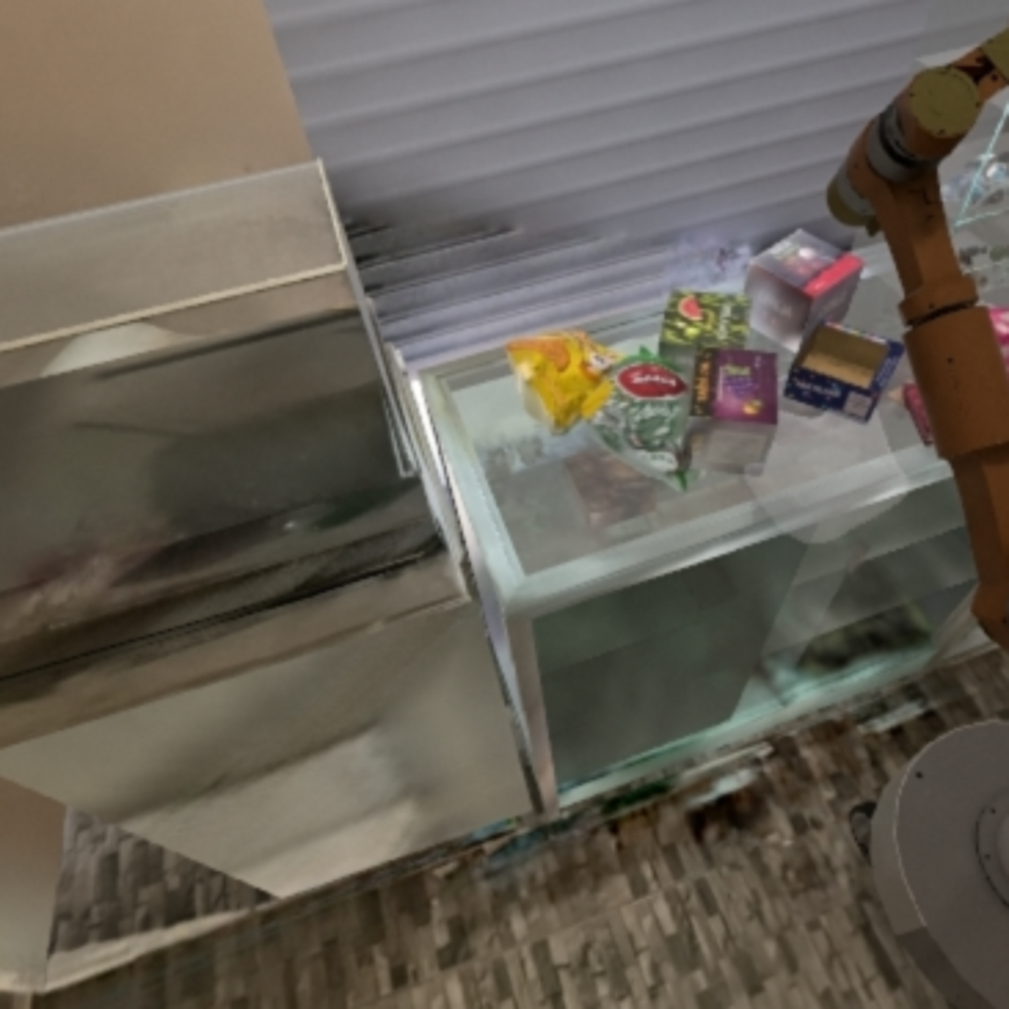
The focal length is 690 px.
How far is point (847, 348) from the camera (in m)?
1.026
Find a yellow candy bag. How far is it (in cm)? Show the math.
Pixel: (558, 381)
Opposite edges: (509, 342), (589, 396)
Size in pixels = sqrt((589 - 509)**2 + (396 - 342)**2) = 97 px
True size ~ 13.5 cm
Distance from the camera = focal length * true size / size in pixels = 690 * 13.5 / 97 = 96.0 cm
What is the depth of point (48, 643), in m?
0.695
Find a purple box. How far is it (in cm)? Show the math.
Pixel: (723, 423)
Opposite edges: (725, 474), (740, 350)
Size in pixels = sqrt((740 - 725)**2 + (474 - 350)**2) = 125 px
True size ~ 16.7 cm
Distance from the camera = focal length * true size / size in pixels = 690 * 16.7 / 125 = 92.2 cm
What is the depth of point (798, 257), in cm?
103.0
